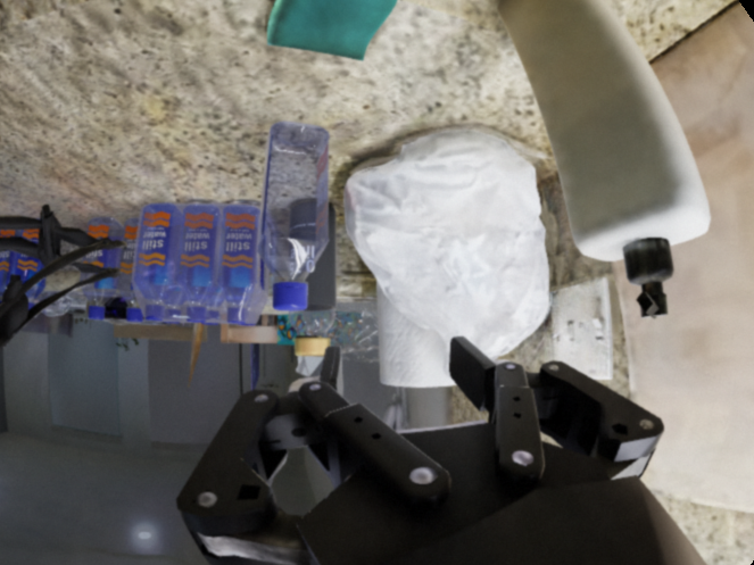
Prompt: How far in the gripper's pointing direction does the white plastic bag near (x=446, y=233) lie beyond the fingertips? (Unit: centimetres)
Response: It's 15.6 cm.

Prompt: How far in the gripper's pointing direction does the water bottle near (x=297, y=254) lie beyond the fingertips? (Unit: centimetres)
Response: It's 12.9 cm.

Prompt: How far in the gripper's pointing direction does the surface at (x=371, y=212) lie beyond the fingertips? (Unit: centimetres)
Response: It's 20.7 cm.

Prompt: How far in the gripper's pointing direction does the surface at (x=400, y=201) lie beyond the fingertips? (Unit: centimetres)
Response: It's 18.5 cm.

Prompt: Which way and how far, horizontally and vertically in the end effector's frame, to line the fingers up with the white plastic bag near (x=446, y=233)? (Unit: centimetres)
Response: The gripper should go 7.8 cm to the right and 4.9 cm up.

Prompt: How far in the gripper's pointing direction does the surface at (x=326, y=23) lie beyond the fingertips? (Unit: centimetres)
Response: It's 5.7 cm.

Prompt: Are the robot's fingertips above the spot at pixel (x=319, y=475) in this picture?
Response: Yes.

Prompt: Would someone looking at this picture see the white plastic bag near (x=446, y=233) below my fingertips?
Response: No.

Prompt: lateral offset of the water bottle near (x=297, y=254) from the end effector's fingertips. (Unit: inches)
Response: My estimate is 2.4 in to the left.

